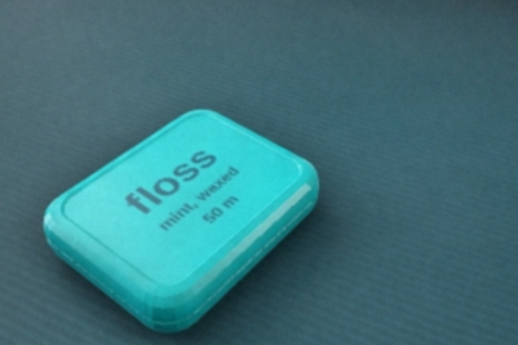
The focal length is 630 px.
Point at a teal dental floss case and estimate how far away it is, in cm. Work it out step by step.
Location: (191, 189)
Opposite edges: (98, 287), (257, 134)
Size in the image = sqrt((257 - 98)^2 + (287 - 134)^2) = 221 px
Physical size ≈ 5.1 cm
Distance from the camera = focal length * physical size / size in the image = 630 * 5.1 / 221 = 14.5 cm
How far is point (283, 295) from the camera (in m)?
0.132
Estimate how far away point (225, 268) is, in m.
0.123
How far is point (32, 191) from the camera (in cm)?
15.3
